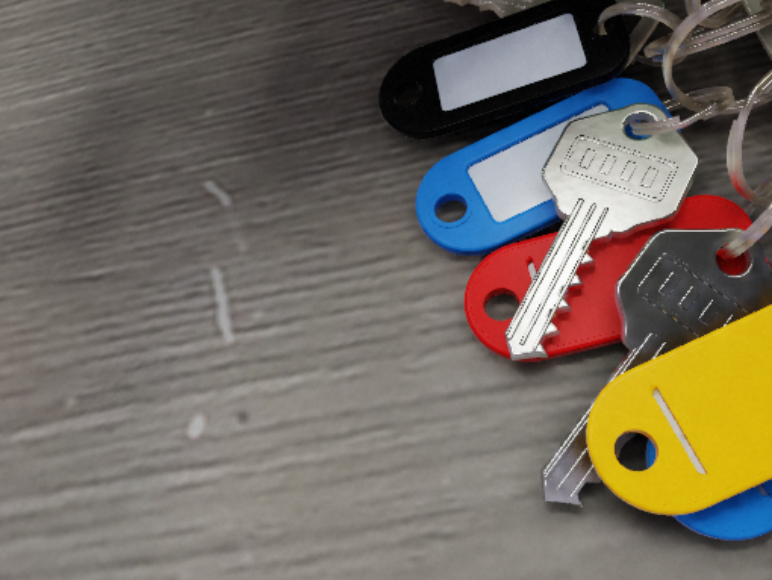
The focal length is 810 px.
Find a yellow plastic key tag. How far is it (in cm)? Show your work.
Pixel: (730, 420)
Edges: (693, 340), (759, 484)
Size in pixels = sqrt((759 - 693)^2 + (484 - 340)^2) = 158 px
True size ≈ 2.2 cm
Depth = focal length * true size / size in pixels = 810 * 2.2 / 158 = 11.3 cm
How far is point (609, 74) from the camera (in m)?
0.15
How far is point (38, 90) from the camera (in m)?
0.20
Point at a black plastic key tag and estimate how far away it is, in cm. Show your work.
Pixel: (456, 82)
Edges: (380, 107), (625, 25)
Size in pixels = sqrt((625 - 380)^2 + (107 - 25)^2) = 258 px
True size ≈ 4.9 cm
Depth = focal length * true size / size in pixels = 810 * 4.9 / 258 = 15.4 cm
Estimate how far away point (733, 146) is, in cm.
12.9
